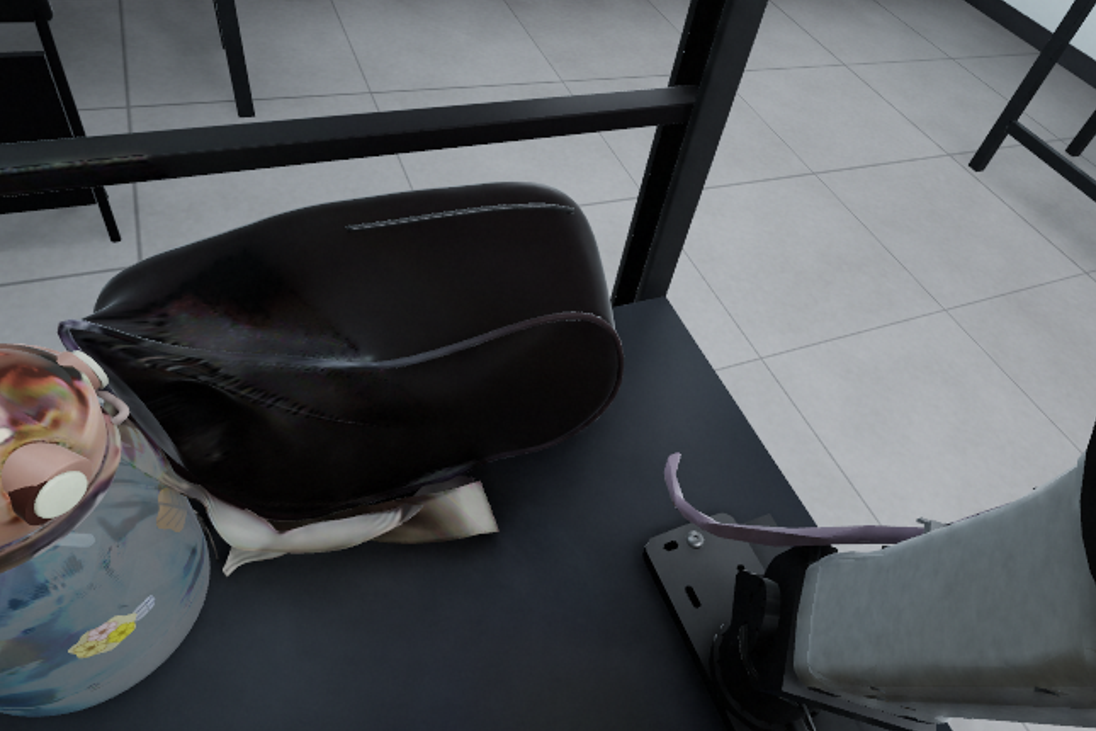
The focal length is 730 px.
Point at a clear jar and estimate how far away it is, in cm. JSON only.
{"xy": [34, 619], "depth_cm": 29.5}
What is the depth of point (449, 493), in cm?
45.7
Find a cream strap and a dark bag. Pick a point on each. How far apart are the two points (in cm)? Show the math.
Cream strap: at (463, 505), depth ≈ 45.8 cm
Dark bag: at (440, 362), depth ≈ 42.5 cm
Offset in the image plane ≈ 9.2 cm
Depth offset = 45.8 - 42.5 = 3.3 cm
Total distance = √(offset in the image plane² + depth offset²) = √(9.2² + 3.3²) = 9.8 cm
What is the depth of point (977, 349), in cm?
183.7
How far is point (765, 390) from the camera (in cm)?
160.6
